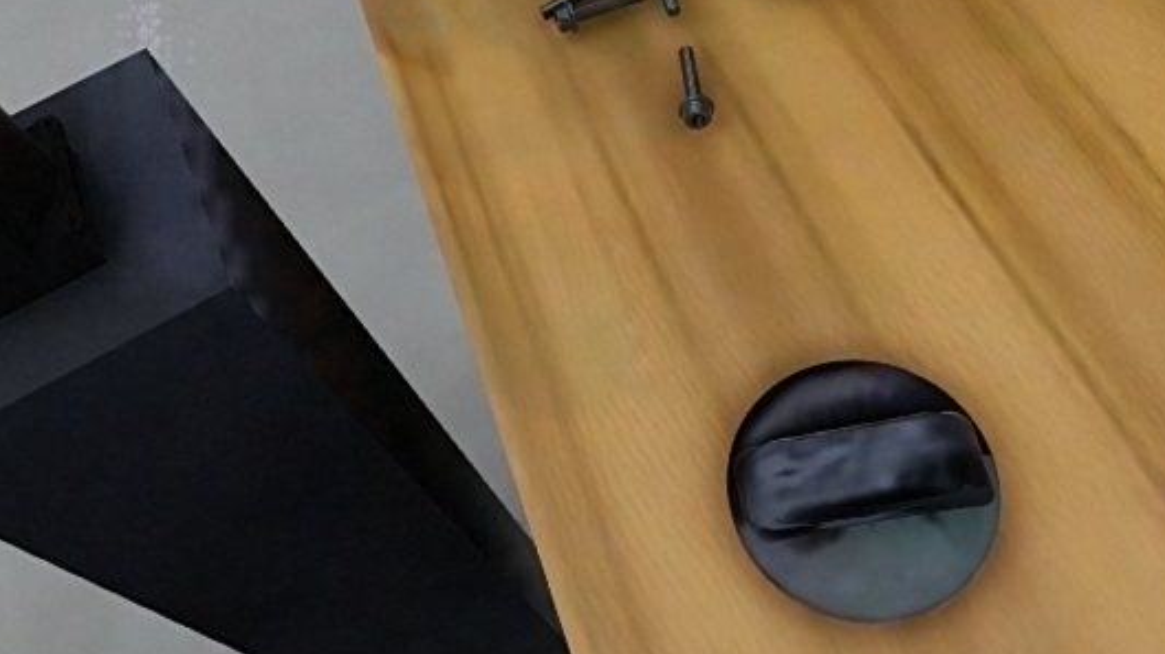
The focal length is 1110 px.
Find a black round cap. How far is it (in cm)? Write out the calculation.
Location: (906, 463)
Endpoints: (764, 392), (962, 590)
Size in the image = √((962 - 764)² + (590 - 392)²) = 280 px
Actual size ≈ 7.3 cm
Distance = focal length · actual size / size in the image = 1110 · 7.3 / 280 = 28.9 cm
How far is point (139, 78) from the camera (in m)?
0.47
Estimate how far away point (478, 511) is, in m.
0.78
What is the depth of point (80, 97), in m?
0.47
